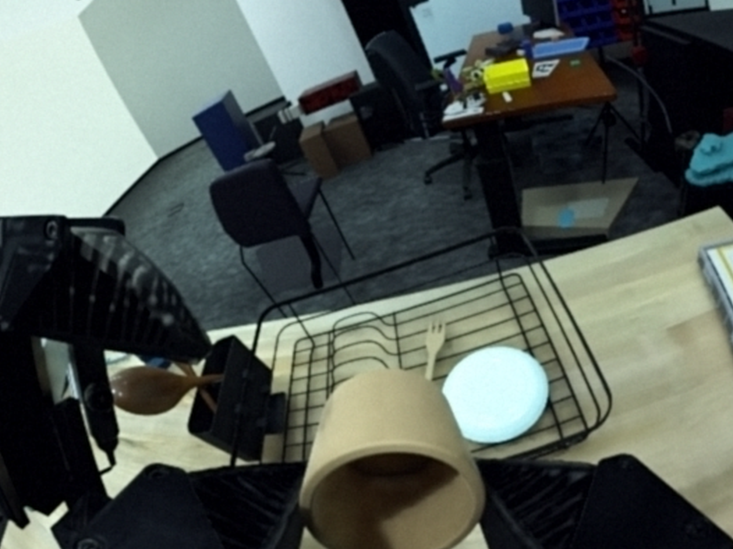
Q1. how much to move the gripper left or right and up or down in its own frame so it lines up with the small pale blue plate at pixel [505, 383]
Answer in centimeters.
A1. 14.0 centimeters right and 8.2 centimeters down

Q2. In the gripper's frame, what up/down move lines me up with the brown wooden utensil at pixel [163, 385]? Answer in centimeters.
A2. 8.4 centimeters down

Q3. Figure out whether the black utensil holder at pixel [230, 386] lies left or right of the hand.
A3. left

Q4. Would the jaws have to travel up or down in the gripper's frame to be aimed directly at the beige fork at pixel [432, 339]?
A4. down

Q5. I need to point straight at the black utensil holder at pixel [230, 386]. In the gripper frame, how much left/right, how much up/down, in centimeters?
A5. 18.3 centimeters left and 10.6 centimeters down

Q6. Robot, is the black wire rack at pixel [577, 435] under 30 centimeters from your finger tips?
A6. yes

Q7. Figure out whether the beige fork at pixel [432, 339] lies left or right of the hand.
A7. right

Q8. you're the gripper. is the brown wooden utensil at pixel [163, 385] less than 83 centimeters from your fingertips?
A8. yes

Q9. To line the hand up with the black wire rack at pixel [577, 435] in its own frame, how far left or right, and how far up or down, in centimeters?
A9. 16.4 centimeters right and 8.5 centimeters down

